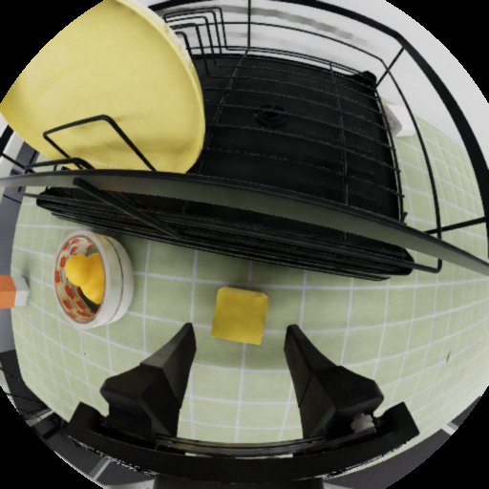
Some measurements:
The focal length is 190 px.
I need the approach-axis distance from the fingertips to the yellow block at (240, 323). In cm, please.
Answer:
About 0.7 cm
To center the yellow block at (240, 323) on the gripper's axis, what sideways and vertical motion is required (cm)?
Answer:
Left by 0.1 cm / up by 0.8 cm
right of the claw: the spot at pixel (425, 187)?
Answer:
Yes
From the tips of the fingers, how far is it to the spot at pixel (108, 287) (cm)?
Answer:
About 11.0 cm
What does the arm have to do, in the gripper's frame, to bring its fingertips to the spot at pixel (371, 332) (cm)?
Answer:
Right by 12.7 cm / down by 3.4 cm / forward by 2.5 cm
I need the approach-axis distance from the fingertips to the spot at pixel (425, 187). In cm, please.
Answer:
About 9.3 cm
